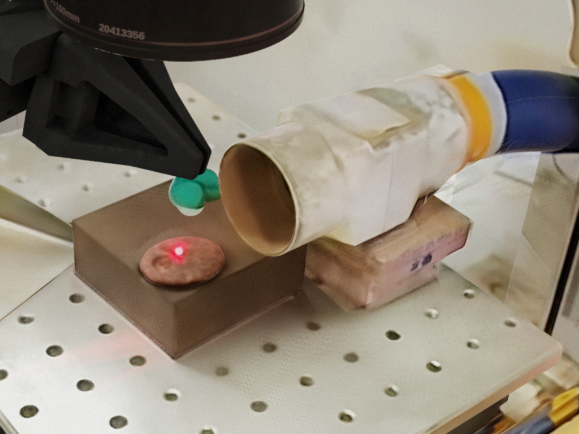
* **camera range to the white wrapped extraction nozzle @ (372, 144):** 42.9 centimetres.
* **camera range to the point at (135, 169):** 55.1 centimetres.
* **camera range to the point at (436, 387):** 42.9 centimetres.
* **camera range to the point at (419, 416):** 41.4 centimetres.
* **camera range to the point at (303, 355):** 43.9 centimetres.
